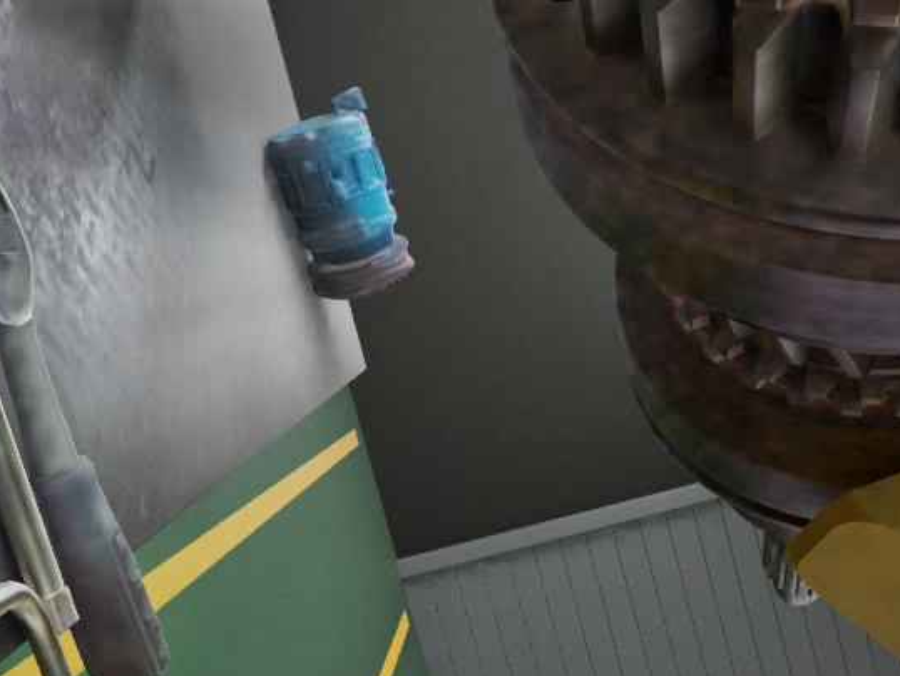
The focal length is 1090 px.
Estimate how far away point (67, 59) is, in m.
0.674
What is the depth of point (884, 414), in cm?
14.0
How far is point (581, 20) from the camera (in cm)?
10.0
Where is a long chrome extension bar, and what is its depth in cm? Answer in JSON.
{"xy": [19, 502], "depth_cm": 43.5}
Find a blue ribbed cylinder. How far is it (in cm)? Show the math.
Pixel: (352, 199)
Endpoints: (313, 117), (369, 295)
Apparent size = √((369 - 313)² + (295 - 117)²) = 187 px
Physical size ≈ 21.4 cm
Distance = focal length × physical size / apparent size = 1090 × 21.4 / 187 = 124.7 cm
